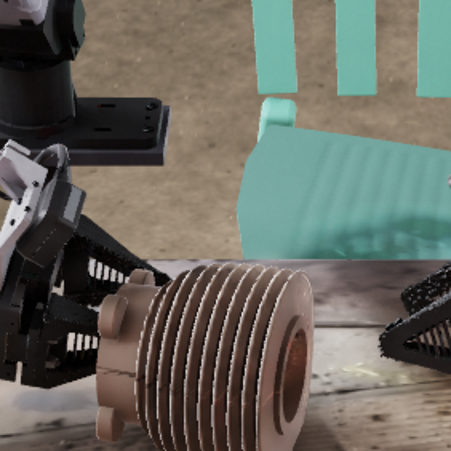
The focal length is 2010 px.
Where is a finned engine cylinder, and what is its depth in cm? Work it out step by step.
Location: (194, 362)
Edges: (97, 352), (310, 379)
Apparent size = √((310 - 97)² + (379 - 352)²) = 215 px
Actual size ≈ 14.0 cm
Depth = focal length · actual size / apparent size = 2010 · 14.0 / 215 = 130.9 cm
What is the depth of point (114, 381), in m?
1.233
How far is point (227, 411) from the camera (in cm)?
120.0
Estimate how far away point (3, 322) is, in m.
1.233
